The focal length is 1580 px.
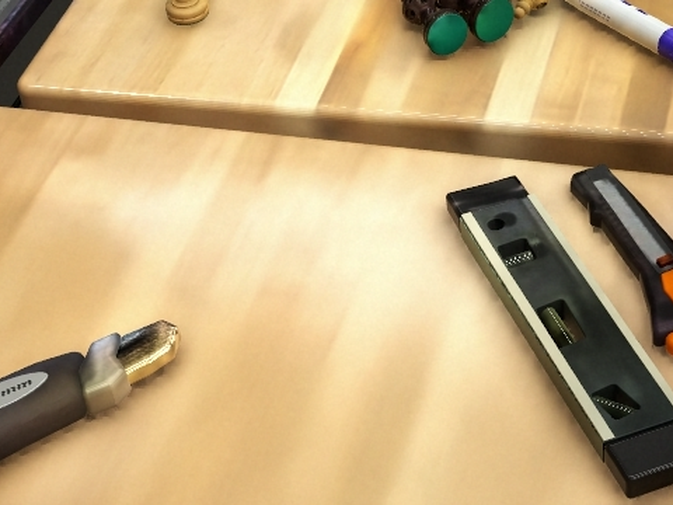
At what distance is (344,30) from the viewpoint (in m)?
1.025

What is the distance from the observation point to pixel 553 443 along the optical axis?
745 millimetres

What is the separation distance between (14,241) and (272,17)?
0.824ft

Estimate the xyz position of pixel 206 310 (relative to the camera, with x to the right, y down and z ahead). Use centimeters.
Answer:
(-6.9, 3.1, 84.0)

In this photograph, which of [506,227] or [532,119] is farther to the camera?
[532,119]

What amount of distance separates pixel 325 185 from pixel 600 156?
0.162 metres

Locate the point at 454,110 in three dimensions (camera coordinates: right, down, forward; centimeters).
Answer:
(7.1, -8.5, 94.8)

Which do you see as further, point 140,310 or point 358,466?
point 140,310

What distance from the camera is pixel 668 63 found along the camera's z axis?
95.8cm

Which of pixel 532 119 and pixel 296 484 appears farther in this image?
pixel 532 119

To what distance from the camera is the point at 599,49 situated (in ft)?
3.205

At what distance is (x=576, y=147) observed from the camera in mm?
927

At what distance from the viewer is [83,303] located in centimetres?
85.5

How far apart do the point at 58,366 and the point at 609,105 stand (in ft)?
1.188

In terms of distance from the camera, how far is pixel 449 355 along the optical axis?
79.6 centimetres

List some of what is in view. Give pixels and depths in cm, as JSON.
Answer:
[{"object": "black spirit level", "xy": [612, 359], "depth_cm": 76.1}, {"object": "white marker", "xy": [648, 27], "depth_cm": 95.8}]

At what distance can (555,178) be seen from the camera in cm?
88.8

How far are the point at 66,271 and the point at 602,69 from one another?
1.128ft
